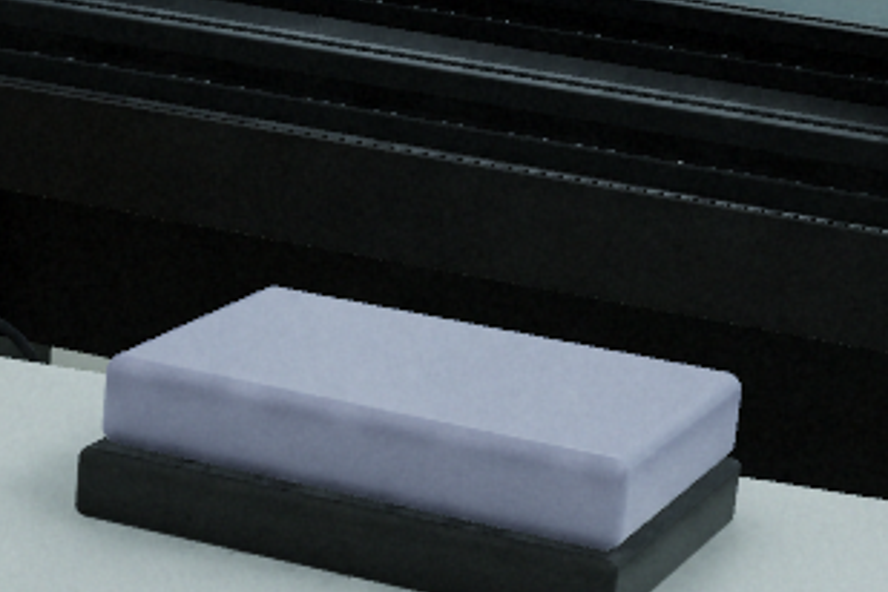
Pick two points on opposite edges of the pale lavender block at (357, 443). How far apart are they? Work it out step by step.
Real span ≈ 10.7 cm
Edges: (103, 395), (732, 515)
Span in the image = √((732 − 103)² + (515 − 395)²) = 640 px
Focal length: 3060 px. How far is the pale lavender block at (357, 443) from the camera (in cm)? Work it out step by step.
Distance = focal length × real span / span in the image = 3060 × 10.7 / 640 = 51.2 cm
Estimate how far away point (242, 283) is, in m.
0.826
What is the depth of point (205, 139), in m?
0.751
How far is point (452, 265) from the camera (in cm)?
73.4
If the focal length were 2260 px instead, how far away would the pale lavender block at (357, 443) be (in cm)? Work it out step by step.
Distance = focal length × real span / span in the image = 2260 × 10.7 / 640 = 37.8 cm
